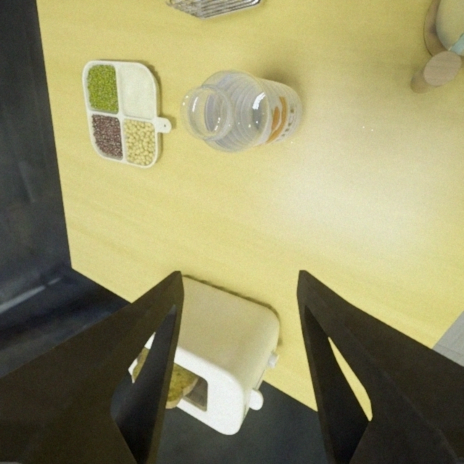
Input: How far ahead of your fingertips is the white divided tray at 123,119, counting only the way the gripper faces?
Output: The white divided tray at 123,119 is 39.8cm ahead.
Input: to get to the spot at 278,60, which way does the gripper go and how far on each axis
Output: I'd say 4.7cm to the right, 9.2cm up and 31.4cm forward.
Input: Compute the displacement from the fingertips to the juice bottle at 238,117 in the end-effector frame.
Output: You'd move 0.2cm to the left, 4.6cm up and 14.8cm forward.
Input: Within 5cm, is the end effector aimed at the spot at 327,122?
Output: no
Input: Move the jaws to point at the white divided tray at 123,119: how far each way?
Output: I'd say 20.0cm to the left and 0.9cm up.
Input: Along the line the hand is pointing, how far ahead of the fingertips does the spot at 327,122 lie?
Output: About 27.6cm.
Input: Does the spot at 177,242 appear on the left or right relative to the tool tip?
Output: Confirmed: left.
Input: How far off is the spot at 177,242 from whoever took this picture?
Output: Looks like 53.4cm.
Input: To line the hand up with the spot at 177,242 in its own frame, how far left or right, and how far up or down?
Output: To center the spot at 177,242 on the tool axis, the gripper moves 12.3cm to the left and 21.5cm down.
